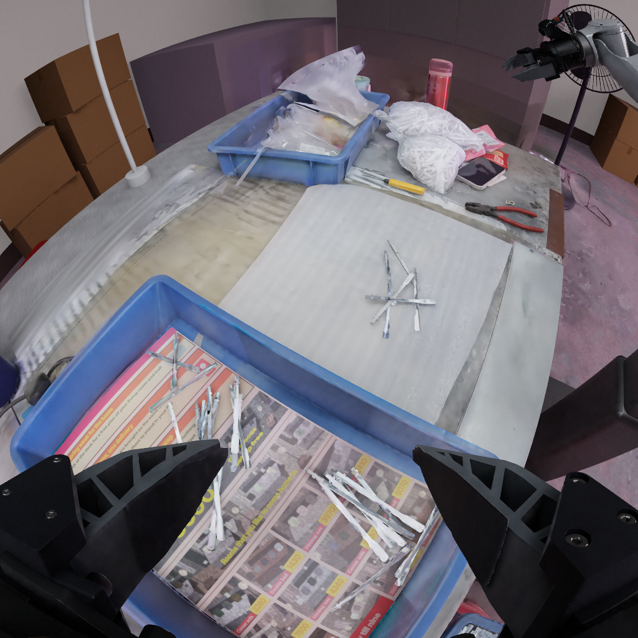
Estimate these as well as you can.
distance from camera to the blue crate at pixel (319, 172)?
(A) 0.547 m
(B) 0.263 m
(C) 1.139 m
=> (A)
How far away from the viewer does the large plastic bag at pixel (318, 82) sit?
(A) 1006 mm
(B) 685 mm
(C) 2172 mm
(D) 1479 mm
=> (B)
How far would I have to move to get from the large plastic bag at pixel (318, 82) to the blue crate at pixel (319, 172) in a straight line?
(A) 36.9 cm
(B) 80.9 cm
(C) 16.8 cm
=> (A)
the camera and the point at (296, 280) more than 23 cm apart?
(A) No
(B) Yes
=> (B)
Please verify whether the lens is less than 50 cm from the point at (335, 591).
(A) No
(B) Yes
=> (B)
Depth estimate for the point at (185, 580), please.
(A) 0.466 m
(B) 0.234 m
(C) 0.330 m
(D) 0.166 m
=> (B)
